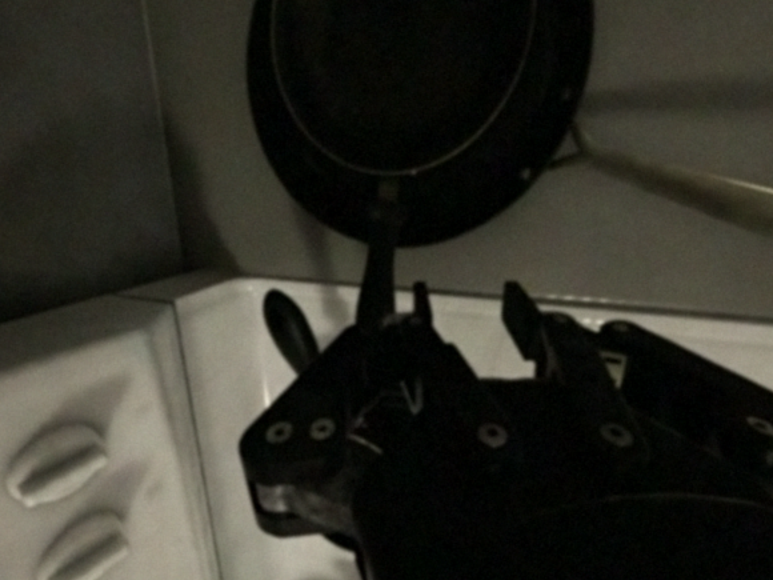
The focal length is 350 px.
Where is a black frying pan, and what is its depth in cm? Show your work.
Location: (433, 42)
Endpoints: (287, 107), (500, 107)
Size in pixels = 500 - 287 = 213 px
Actual size ≈ 16.9 cm
Depth = focal length · actual size / size in pixels = 350 · 16.9 / 213 = 27.8 cm
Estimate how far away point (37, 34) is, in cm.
29.0
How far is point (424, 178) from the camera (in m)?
0.310
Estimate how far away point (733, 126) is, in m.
0.240
